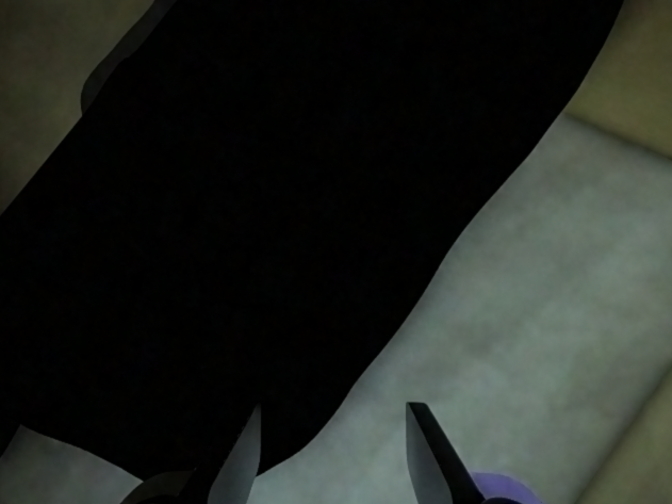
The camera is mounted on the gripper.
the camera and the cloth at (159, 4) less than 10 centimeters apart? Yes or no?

No

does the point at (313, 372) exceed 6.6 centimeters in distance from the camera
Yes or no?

Yes

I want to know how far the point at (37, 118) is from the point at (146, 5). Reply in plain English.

The point at (37, 118) and the point at (146, 5) sit about 12.8 centimeters from each other.

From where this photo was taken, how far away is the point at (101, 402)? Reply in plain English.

Seen from the camera, the point at (101, 402) lies at a depth of 12.7 centimeters.

